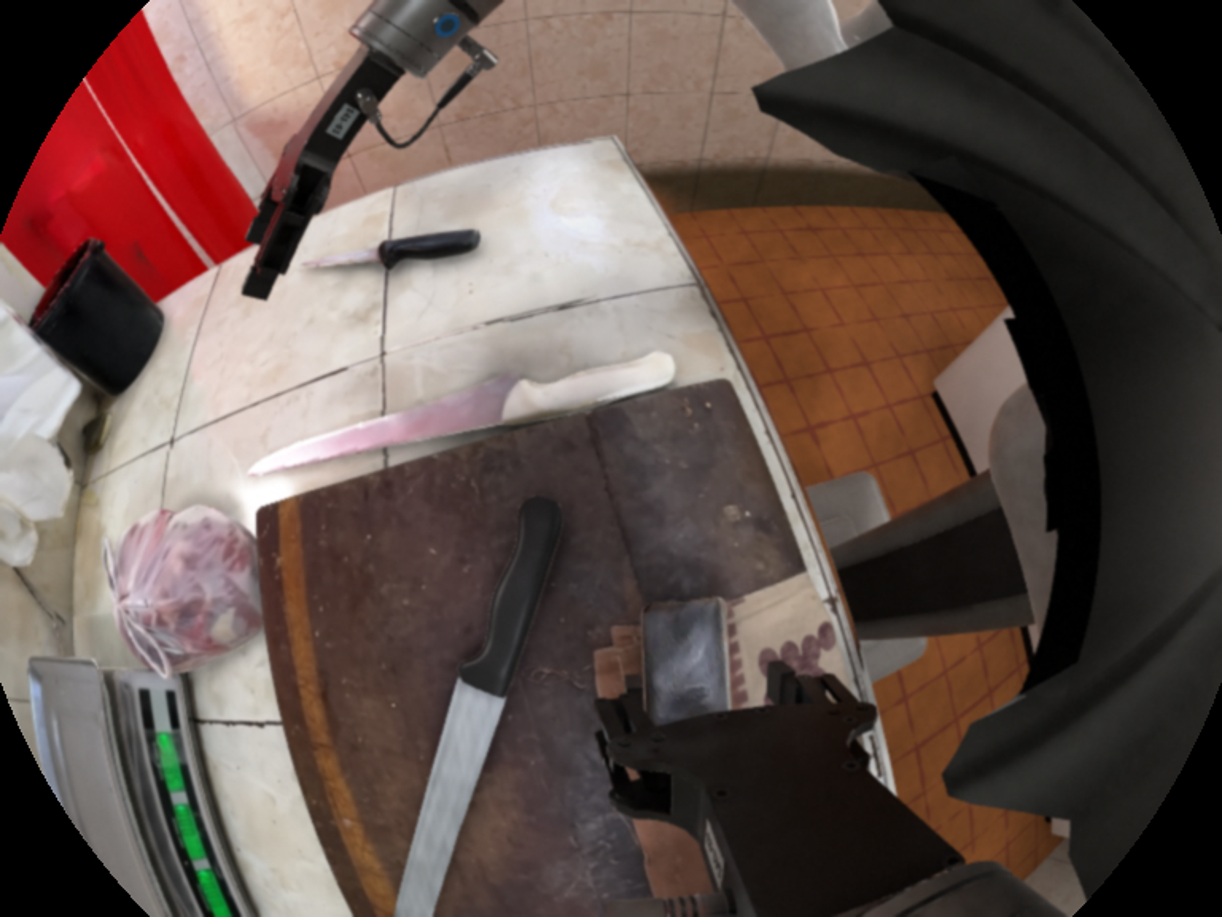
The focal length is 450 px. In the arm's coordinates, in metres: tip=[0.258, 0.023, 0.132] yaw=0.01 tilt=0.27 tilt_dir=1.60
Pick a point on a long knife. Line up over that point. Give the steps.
Long knife: pixel (572, 390)
Spot straight below the gripper: (684, 675)
Error right in the image ~ -0.068 m
Error up in the image ~ 0.209 m
Image right, in the arm's axes = (cos(yaw), sin(yaw)) = (cos(0.01), sin(0.01)) = (1.000, 0.010)
Image up, in the arm's axes = (-sin(yaw), cos(yaw)) = (-0.010, 1.000)
Move = error right * image right + error up * image up = -0.068 * (1.000, 0.010) + 0.209 * (-0.010, 1.000) = (-0.070, 0.208) m
New position = tip + move = (0.258, 0.023) + (-0.070, 0.208) = (0.188, 0.231) m
Distance to move = sqrt((-0.070)**2 + 0.208**2) = 0.219 m
Lined up before the move (within 0.02 m)? 0.219 >= 0.02, so no
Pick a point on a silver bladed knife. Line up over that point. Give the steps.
Silver bladed knife: pixel (508, 613)
Spot straight below the gripper: (684, 675)
Error right in the image ~ -0.103 m
Error up in the image ~ 0.038 m
Image right, in the arm's axes = (cos(yaw), sin(yaw)) = (cos(0.01), sin(0.01)) = (1.000, 0.010)
Image up, in the arm's axes = (-sin(yaw), cos(yaw)) = (-0.010, 1.000)
Move = error right * image right + error up * image up = -0.103 * (1.000, 0.010) + 0.038 * (-0.010, 1.000) = (-0.103, 0.037) m
New position = tip + move = (0.258, 0.023) + (-0.103, 0.037) = (0.155, 0.060) m
Distance to move = sqrt((-0.103)**2 + 0.037**2) = 0.109 m
Lined up before the move (within 0.02 m)? 0.109 >= 0.02, so no
